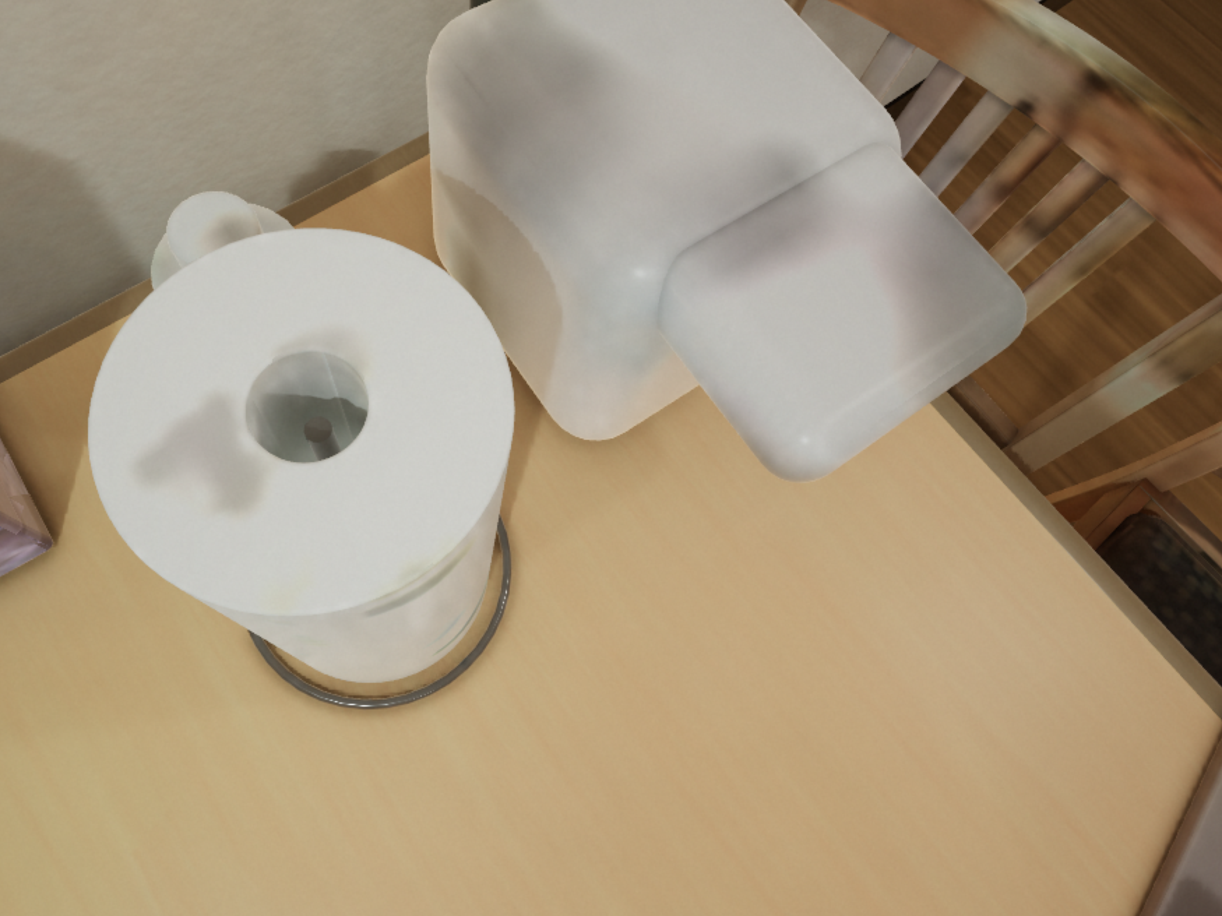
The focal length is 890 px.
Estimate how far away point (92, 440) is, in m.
0.285
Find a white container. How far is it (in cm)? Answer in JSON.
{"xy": [651, 260], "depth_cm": 40.5}
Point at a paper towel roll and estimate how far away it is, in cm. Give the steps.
Position in the image: (337, 541)
Endpoints: (205, 604), (467, 292)
Size in the image = √((467 - 205)² + (604 - 292)²) = 407 px
Physical size ≈ 13.4 cm
Distance from the camera = focal length · physical size / size in the image = 890 · 13.4 / 407 = 29.3 cm
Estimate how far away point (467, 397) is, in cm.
30.4
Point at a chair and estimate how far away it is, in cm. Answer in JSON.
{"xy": [1059, 80], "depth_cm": 66.7}
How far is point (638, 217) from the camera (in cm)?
40.9
